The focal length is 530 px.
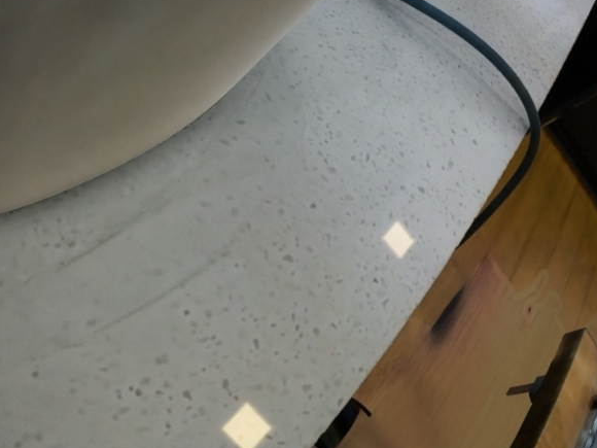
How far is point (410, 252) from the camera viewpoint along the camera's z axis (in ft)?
0.89

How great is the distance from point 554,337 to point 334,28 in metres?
1.84

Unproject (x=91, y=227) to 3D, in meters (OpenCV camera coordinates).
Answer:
(-0.079, 0.002, 0.192)

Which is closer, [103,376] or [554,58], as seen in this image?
[103,376]

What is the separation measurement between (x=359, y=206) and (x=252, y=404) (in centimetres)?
11.3

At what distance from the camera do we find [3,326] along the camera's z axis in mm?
163

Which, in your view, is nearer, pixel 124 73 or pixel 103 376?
pixel 124 73

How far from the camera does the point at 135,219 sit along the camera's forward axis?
203 millimetres

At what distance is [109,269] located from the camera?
0.19 m

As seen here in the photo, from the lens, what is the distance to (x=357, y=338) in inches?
9.30

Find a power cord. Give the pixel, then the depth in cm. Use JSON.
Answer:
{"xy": [435, 13], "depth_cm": 33.8}

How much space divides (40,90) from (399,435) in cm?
138.6

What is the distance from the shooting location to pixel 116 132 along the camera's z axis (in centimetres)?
15.8

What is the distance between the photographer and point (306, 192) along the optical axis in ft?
0.82

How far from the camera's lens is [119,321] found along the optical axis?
186 millimetres

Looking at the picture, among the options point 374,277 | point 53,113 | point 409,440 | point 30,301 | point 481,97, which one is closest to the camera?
point 53,113

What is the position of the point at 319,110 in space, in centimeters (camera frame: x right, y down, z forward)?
(1.1, -6.0, 27.5)

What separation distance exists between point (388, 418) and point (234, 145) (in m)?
1.24
